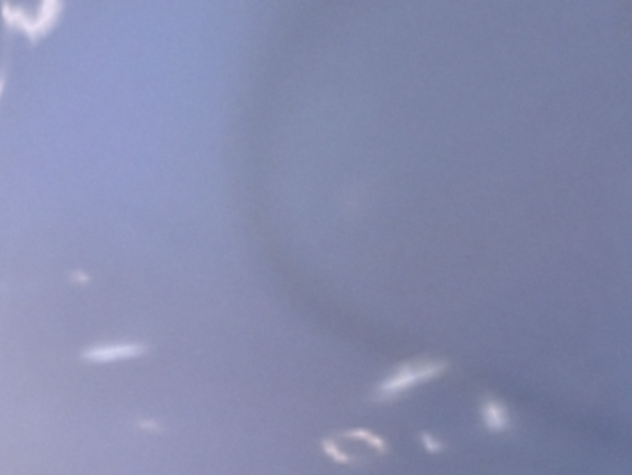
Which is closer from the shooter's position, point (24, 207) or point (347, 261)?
point (347, 261)

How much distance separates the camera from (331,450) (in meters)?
0.09

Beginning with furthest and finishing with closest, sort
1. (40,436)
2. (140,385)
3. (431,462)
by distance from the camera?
(40,436), (140,385), (431,462)

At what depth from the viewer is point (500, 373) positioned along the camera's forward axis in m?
0.08

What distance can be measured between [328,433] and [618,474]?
2.7 centimetres

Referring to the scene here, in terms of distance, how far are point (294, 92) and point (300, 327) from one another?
0.02m

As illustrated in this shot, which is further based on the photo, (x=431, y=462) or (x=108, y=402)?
(x=108, y=402)

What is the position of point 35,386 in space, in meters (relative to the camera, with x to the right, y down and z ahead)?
(-0.031, 0.017, 0.134)

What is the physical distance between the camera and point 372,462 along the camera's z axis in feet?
0.29

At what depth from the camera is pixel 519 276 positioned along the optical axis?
73mm

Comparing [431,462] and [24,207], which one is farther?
[24,207]

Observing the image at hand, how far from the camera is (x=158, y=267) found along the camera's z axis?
10.7cm

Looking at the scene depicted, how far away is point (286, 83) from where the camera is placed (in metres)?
0.09

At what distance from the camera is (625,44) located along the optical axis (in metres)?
0.06

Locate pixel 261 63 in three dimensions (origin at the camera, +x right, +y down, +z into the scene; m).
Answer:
(-0.004, -0.013, 0.088)

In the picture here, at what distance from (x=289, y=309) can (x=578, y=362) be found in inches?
1.09

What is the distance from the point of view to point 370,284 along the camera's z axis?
8.5 centimetres

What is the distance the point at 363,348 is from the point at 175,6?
3.1 centimetres

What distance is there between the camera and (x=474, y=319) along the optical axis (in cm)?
7.8

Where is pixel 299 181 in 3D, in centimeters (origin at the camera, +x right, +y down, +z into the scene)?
(-0.1, -0.4, 8.9)

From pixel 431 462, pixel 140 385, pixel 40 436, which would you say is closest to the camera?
pixel 431 462

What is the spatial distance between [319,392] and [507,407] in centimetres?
1.9

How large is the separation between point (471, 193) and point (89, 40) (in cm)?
4.6
